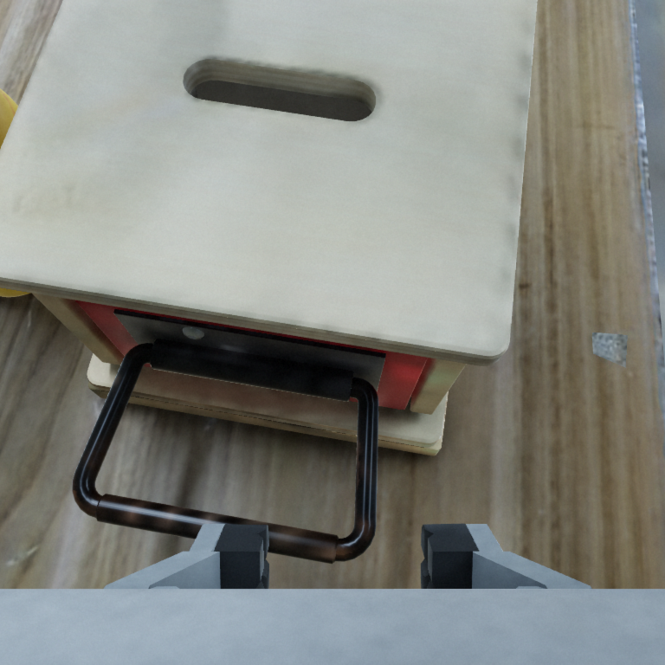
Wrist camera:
Question: how far to strafe and how far to raise or lower to aim at point 219,6
Answer: Left 4 cm, up 15 cm.

Question: Which way is point 248,107 from the gripper, left or right?
Answer: Left.

Question: If the hand keeps moving straight where it points, how far until the fingertips are level with point 248,107?
Answer: About 5 cm.

